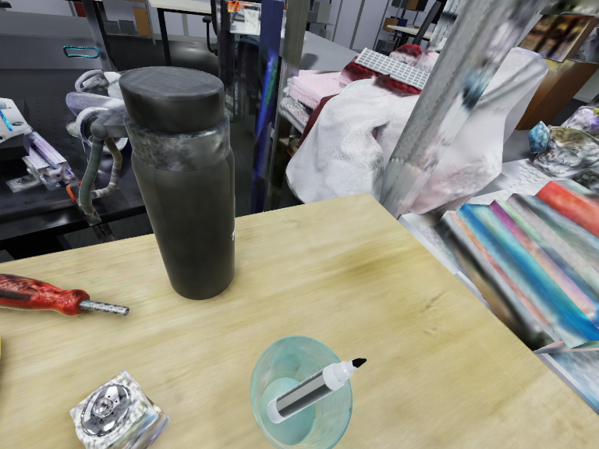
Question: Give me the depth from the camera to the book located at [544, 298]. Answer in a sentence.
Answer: The distance between the lens and the book located at [544, 298] is 38.6cm.

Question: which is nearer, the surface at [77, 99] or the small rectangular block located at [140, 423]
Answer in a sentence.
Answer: Of the surface at [77, 99] and the small rectangular block located at [140, 423], nearest the camera position is the small rectangular block located at [140, 423].

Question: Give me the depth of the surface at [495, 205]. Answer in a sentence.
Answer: Looking through the camera, the surface at [495, 205] is about 50.9cm away.

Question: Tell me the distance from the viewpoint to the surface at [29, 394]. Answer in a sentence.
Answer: Seen from the camera, the surface at [29, 394] lies at a depth of 20.6cm.

